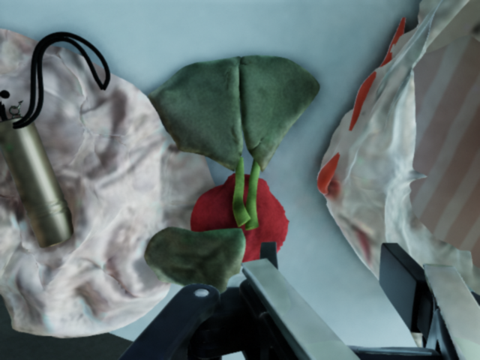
In the wrist view, how should the gripper be shifted to sit in line with the spot at pixel (176, 110) in millimeters? Use signs: + is right and up.
-95, +67

From the TCP, which is closer: the spot at pixel (356, 250) or the spot at pixel (175, 207)?
spot at pixel (175, 207)

how far do I still have to push forward to be even with the spot at pixel (176, 110)
In millimeters, please.
100

